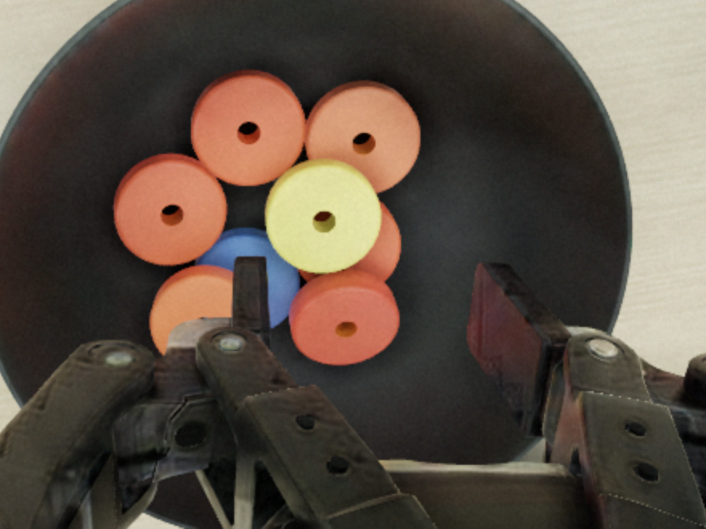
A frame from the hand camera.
(1) What is the true 3D distance from the yellow disc at (x=339, y=234) to the red disc at (x=369, y=314) in centimeters?
Solution: 3.1 cm
(2) Determine the physical width of the yellow disc at (x=339, y=234). [centimeters]
Solution: 3.6 cm
(3) From this vantage point, how far off is the red disc at (x=369, y=314) in centimeters?
Solution: 24.0 cm
